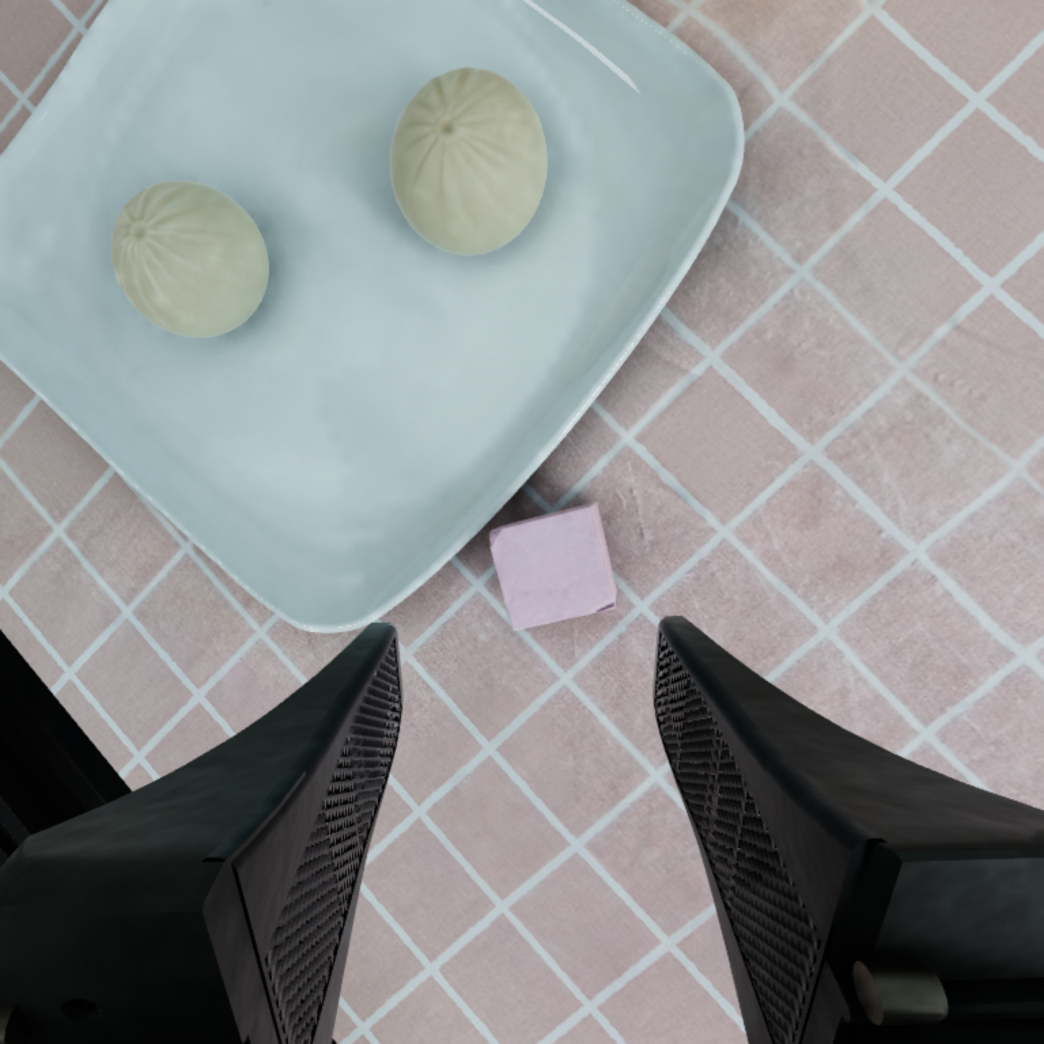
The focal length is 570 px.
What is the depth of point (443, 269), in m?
0.211
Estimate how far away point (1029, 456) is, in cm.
18.9
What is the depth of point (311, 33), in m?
0.217
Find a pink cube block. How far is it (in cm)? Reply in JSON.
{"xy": [563, 562], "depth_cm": 17.8}
